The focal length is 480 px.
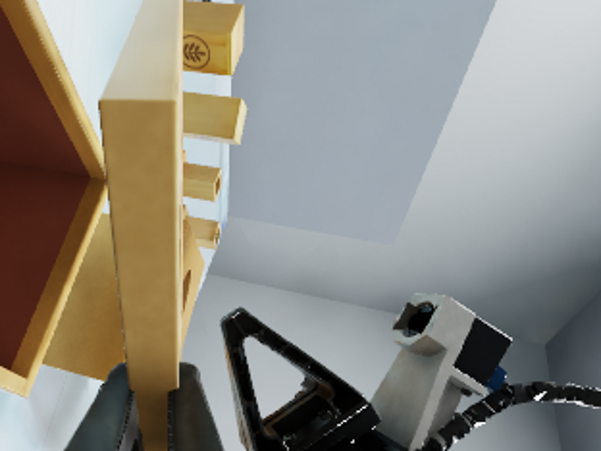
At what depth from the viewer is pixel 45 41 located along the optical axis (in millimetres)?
162

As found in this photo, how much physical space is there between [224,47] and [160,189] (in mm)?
420

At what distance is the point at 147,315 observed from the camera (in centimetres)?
6.8

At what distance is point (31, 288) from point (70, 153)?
0.066 m

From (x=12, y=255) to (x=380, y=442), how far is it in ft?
0.650

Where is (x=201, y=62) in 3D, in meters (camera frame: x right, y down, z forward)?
(-0.099, -0.147, 0.461)

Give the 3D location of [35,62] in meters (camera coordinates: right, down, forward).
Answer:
(-0.099, -0.060, 0.168)

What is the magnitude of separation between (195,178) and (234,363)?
0.401 m

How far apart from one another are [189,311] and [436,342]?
0.242 m

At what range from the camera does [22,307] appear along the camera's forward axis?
7.45 inches

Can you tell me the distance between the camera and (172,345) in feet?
0.237

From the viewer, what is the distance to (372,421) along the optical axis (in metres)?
0.233

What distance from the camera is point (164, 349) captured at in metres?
0.072

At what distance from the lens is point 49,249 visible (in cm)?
20.5

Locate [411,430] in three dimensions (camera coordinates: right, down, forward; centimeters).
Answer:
(5.1, 10.2, 24.0)

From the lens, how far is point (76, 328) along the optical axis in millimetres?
298

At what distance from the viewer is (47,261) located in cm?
20.2
